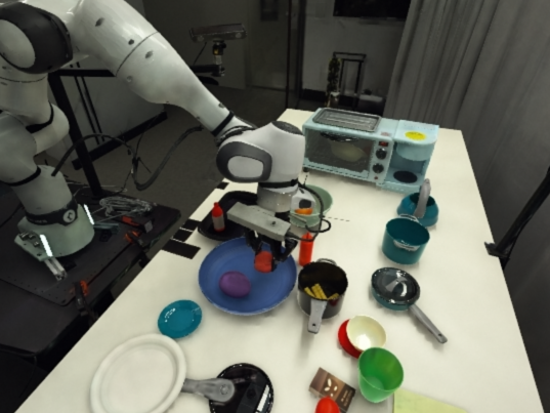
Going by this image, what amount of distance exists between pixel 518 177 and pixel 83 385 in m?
1.674

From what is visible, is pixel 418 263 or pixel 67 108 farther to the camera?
pixel 67 108

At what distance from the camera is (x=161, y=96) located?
56.8 cm

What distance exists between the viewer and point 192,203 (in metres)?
2.385

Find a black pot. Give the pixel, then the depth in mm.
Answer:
(332, 282), 791 mm

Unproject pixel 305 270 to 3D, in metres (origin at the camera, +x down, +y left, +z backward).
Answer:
(0.152, -0.074, -0.766)

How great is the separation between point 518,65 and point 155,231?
1767 millimetres

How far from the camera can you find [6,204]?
1118 mm

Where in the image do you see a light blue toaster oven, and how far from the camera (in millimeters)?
(330, 151), 1157 millimeters

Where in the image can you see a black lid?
(238,406)

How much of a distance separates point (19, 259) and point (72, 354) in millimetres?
431

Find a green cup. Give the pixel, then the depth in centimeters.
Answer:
(388,371), 60.9 centimeters

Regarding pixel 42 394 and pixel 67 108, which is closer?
pixel 42 394

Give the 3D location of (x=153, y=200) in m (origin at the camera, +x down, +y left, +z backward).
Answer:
(-0.048, 0.934, -2.413)

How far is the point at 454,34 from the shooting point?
75.39 inches

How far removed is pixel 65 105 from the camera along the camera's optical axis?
95.3cm

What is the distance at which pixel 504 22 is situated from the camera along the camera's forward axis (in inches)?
63.18

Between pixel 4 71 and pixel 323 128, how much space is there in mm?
866

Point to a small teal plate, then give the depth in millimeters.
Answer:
(189, 317), 735 millimeters

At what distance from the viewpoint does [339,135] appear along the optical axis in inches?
43.40

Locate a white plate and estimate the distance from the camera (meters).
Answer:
(153,370), 0.638 meters

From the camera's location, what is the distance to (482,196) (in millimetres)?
1662

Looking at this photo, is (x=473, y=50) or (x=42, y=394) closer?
(x=42, y=394)
